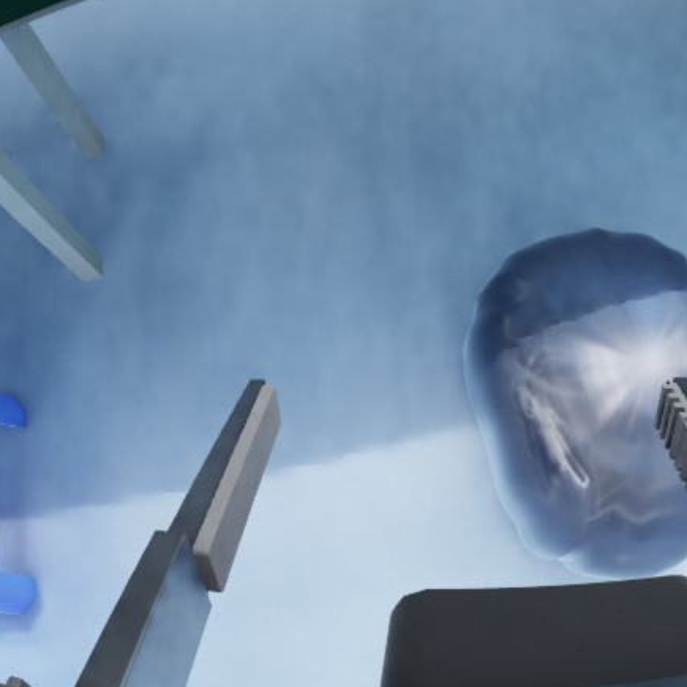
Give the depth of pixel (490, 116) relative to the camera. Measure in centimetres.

approximately 106.1 centimetres

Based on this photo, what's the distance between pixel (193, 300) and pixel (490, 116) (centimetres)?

approximately 62.5 centimetres

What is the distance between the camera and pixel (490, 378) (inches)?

approximately 27.8 inches

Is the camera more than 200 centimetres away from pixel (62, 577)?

no

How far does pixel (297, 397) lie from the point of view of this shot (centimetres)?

approximately 94.1 centimetres

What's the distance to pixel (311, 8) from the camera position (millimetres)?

approximately 1217 millimetres

